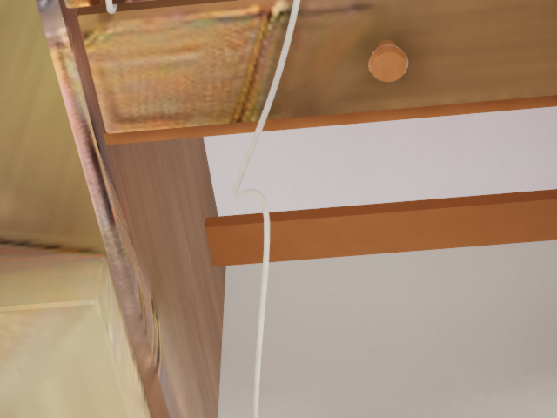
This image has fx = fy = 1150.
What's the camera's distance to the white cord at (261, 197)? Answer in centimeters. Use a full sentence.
The white cord at (261, 197) lies at roughly 90.1 cm from the camera.
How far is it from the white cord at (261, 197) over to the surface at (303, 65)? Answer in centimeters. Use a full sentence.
The Euclidean distance from the white cord at (261, 197) to the surface at (303, 65) measures 10.8 cm.
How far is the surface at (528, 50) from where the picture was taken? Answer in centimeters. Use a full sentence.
From the viewpoint of this photo, the surface at (528, 50) is 87.2 cm away.
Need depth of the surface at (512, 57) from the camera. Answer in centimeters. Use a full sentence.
The surface at (512, 57) is at a depth of 87.6 cm.
